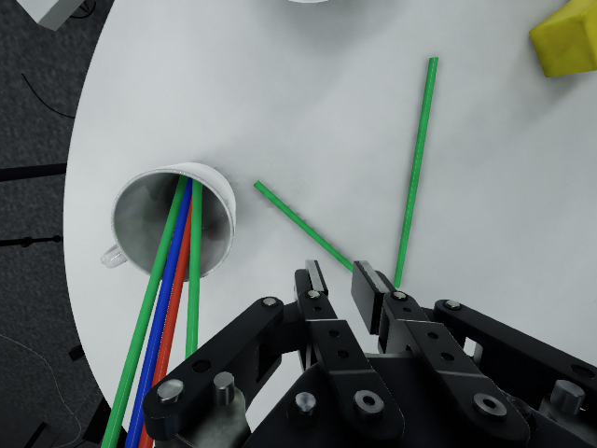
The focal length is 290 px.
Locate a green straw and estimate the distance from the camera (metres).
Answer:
[398, 270], 0.355 metres

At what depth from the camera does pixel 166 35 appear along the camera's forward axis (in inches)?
9.93

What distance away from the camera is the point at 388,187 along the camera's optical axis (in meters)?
0.33

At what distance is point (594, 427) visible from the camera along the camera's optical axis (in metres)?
0.08

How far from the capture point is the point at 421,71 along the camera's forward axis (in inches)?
11.39

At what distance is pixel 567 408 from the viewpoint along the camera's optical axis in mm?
83

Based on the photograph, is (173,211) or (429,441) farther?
(173,211)

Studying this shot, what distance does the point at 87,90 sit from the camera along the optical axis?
258 mm

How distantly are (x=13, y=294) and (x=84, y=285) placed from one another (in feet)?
3.91

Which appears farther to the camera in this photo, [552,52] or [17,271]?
[17,271]

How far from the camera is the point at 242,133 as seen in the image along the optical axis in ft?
0.95

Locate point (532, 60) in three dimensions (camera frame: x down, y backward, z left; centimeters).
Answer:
(-15.7, -29.8, -22.2)

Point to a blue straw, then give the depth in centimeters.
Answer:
(173, 255), 23.0 centimeters

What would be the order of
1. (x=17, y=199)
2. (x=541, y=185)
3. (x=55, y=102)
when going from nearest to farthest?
1. (x=541, y=185)
2. (x=55, y=102)
3. (x=17, y=199)

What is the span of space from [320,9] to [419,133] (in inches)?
5.83

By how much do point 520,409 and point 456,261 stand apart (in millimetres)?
326

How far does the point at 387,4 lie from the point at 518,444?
31.8cm

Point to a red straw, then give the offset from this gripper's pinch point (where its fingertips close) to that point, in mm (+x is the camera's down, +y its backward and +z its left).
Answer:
(179, 275), offset (10, -55, 114)

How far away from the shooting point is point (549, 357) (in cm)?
9.3

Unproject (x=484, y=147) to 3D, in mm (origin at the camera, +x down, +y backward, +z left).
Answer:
(-81, -323, -193)
